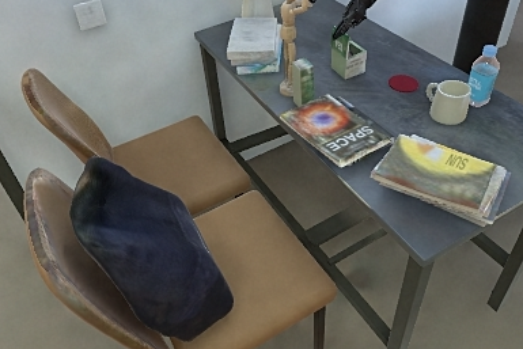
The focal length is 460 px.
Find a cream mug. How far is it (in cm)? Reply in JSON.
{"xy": [451, 109], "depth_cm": 118.1}
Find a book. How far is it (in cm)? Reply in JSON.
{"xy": [322, 118], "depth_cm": 119.7}
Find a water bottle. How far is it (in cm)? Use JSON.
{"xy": [481, 94], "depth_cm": 122.9}
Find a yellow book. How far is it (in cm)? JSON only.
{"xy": [429, 179], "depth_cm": 92.2}
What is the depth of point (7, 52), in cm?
144.1
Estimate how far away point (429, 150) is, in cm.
98.8
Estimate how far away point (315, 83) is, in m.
1.41
